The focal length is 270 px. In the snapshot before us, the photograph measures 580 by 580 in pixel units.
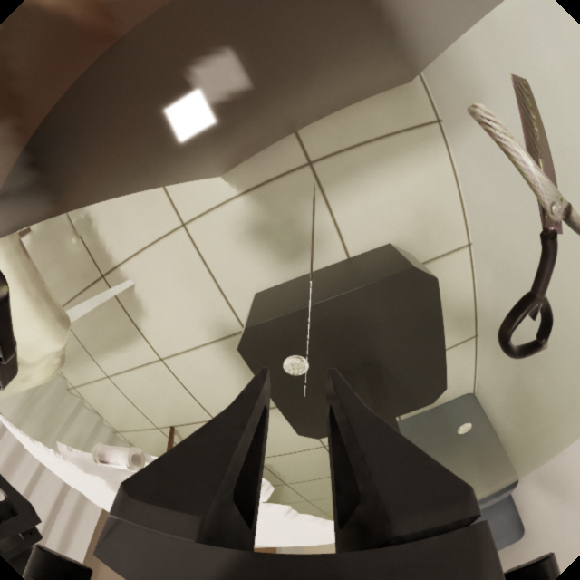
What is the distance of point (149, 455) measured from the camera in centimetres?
17.1

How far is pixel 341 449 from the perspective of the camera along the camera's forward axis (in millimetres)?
85

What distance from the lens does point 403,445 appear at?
0.168 ft

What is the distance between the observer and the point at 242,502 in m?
0.072

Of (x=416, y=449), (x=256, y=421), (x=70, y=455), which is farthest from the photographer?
(x=70, y=455)

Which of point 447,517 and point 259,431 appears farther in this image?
point 259,431

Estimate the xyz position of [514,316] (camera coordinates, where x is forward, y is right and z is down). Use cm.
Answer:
(9.8, 10.8, 1.3)

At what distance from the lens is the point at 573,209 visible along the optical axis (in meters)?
0.070

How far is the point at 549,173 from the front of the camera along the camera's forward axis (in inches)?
2.77

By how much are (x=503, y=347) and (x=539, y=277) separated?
0.040 metres

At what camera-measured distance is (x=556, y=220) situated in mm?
77

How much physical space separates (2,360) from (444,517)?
0.755 ft

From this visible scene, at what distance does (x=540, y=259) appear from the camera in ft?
0.290

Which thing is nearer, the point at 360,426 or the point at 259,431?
the point at 360,426

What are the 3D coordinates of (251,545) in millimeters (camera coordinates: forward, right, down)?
(62, -13, 87)

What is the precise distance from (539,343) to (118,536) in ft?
0.625

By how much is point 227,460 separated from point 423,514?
0.130 feet
